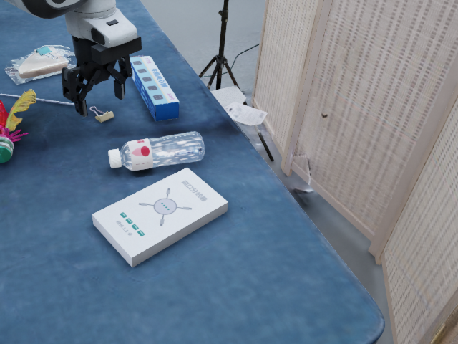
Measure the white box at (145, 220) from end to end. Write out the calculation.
True span ~ 19.2 cm
Endpoints: (109, 242), (207, 184)
Span in pixels = sqrt((207 - 109)**2 + (242 - 184)**2) = 114 px
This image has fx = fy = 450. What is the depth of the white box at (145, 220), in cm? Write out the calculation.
Depth = focal length * true span / span in pixels = 450 * 19.2 / 114 = 75.8 cm
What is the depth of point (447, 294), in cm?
109.1
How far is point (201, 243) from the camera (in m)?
0.71
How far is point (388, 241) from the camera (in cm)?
157.9
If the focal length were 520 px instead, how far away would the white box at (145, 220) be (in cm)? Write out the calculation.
Depth = focal length * true span / span in pixels = 520 * 19.2 / 114 = 87.6 cm
